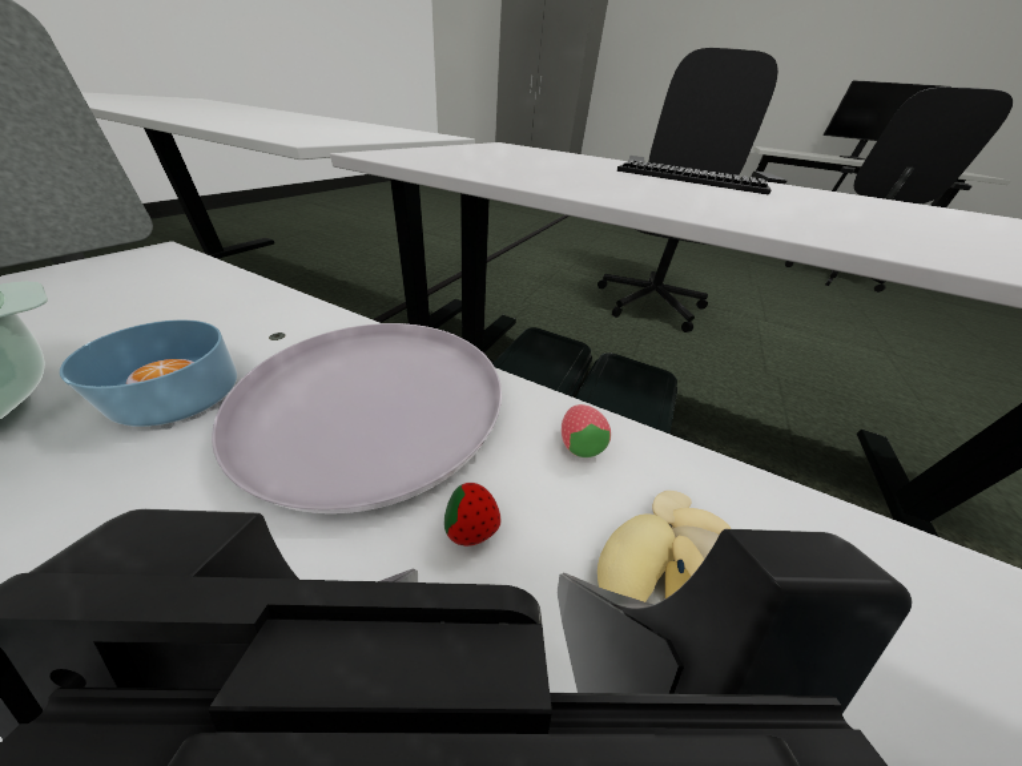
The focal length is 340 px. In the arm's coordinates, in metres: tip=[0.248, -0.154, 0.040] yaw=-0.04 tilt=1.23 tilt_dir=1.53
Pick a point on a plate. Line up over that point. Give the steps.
Plate: pixel (324, 426)
Going straight down, the gripper lands at: (482, 645)
Error right in the picture ≈ -0.167 m
Error up in the picture ≈ 0.170 m
Picture right, in the arm's axes = (cos(yaw), sin(yaw)) = (cos(-0.04), sin(-0.04)) = (0.999, -0.040)
Picture up, in the arm's axes = (-sin(yaw), cos(yaw)) = (0.040, 0.999)
Move = error right · picture right + error up · picture up = -0.167 · (0.999, -0.040) + 0.170 · (0.040, 0.999) = (-0.160, 0.177) m
Target = tip + move = (0.248, -0.154) + (-0.160, 0.177) = (0.088, 0.023) m
Length of the move = √((-0.160)² + 0.177²) = 0.239 m
Lined up before the move (within 0.02 m)? 0.239 ≥ 0.02, so no
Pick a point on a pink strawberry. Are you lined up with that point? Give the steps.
Pink strawberry: pixel (578, 426)
Going straight down, the gripper lands at: (482, 645)
Error right in the picture ≈ 0.076 m
Error up in the picture ≈ 0.154 m
Picture right, in the arm's axes = (cos(yaw), sin(yaw)) = (cos(-0.04), sin(-0.04)) = (0.999, -0.040)
Picture up, in the arm's axes = (-sin(yaw), cos(yaw)) = (0.040, 0.999)
Move = error right · picture right + error up · picture up = 0.076 · (0.999, -0.040) + 0.154 · (0.040, 0.999) = (0.082, 0.151) m
Target = tip + move = (0.248, -0.154) + (0.082, 0.151) = (0.330, -0.003) m
Length of the move = √(0.082² + 0.151²) = 0.172 m
Lined up (within 0.02 m)? 0.172 ≥ 0.02, so no
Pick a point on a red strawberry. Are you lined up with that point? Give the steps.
Red strawberry: pixel (471, 499)
Going straight down, the gripper lands at: (482, 645)
Error right in the picture ≈ -0.014 m
Error up in the picture ≈ 0.075 m
Picture right, in the arm's axes = (cos(yaw), sin(yaw)) = (cos(-0.04), sin(-0.04)) = (0.999, -0.040)
Picture up, in the arm's axes = (-sin(yaw), cos(yaw)) = (0.040, 0.999)
Move = error right · picture right + error up · picture up = -0.014 · (0.999, -0.040) + 0.075 · (0.040, 0.999) = (-0.011, 0.075) m
Target = tip + move = (0.248, -0.154) + (-0.011, 0.075) = (0.237, -0.079) m
Length of the move = √((-0.011)² + 0.075²) = 0.076 m
Lined up (within 0.02 m)? 0.076 ≥ 0.02, so no
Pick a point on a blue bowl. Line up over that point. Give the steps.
Blue bowl: pixel (119, 353)
Going straight down, the gripper lands at: (482, 645)
Error right in the picture ≈ -0.383 m
Error up in the picture ≈ 0.223 m
Picture right, in the arm's axes = (cos(yaw), sin(yaw)) = (cos(-0.04), sin(-0.04)) = (0.999, -0.040)
Picture up, in the arm's axes = (-sin(yaw), cos(yaw)) = (0.040, 0.999)
Move = error right · picture right + error up · picture up = -0.383 · (0.999, -0.040) + 0.223 · (0.040, 0.999) = (-0.374, 0.238) m
Target = tip + move = (0.248, -0.154) + (-0.374, 0.238) = (-0.126, 0.084) m
Length of the move = √((-0.374)² + 0.238²) = 0.443 m
Lined up before the move (within 0.02 m)? 0.443 ≥ 0.02, so no
